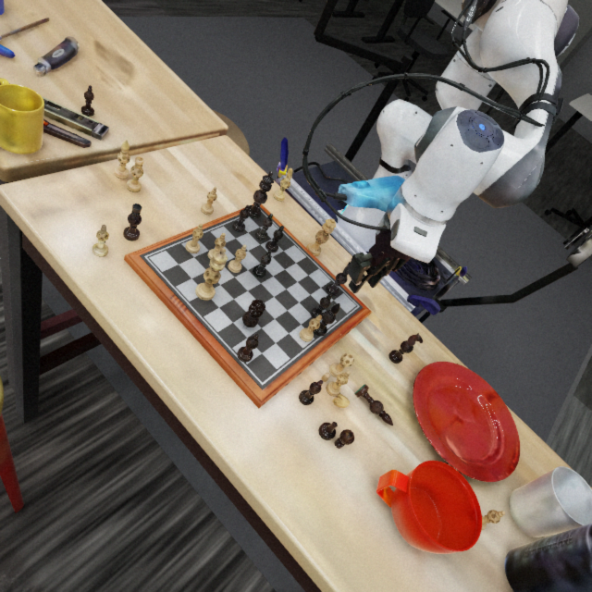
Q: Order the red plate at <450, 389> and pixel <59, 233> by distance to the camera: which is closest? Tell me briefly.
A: Pixel <59, 233> is closer to the camera.
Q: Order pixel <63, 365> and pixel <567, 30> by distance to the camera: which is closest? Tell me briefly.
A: Pixel <567, 30> is closer to the camera.
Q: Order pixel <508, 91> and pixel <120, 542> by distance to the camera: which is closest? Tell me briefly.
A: Pixel <508, 91> is closer to the camera.
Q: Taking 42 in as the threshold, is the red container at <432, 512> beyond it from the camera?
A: No
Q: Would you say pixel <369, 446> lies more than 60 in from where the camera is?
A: No
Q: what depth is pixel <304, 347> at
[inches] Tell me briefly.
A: The camera is 35.6 in from pixel <304, 347>.
